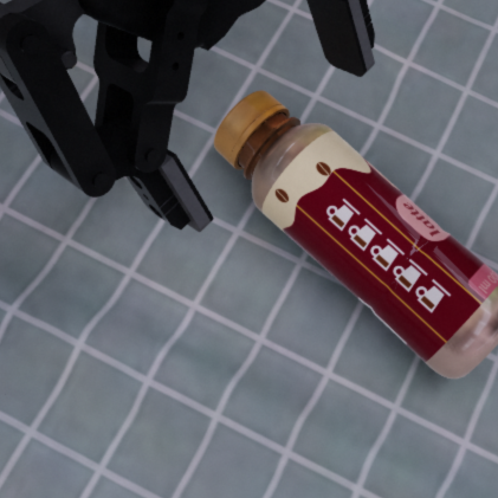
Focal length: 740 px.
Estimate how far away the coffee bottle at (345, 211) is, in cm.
35.5
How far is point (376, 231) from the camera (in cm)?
34.6
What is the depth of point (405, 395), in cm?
37.5
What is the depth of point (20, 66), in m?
0.192
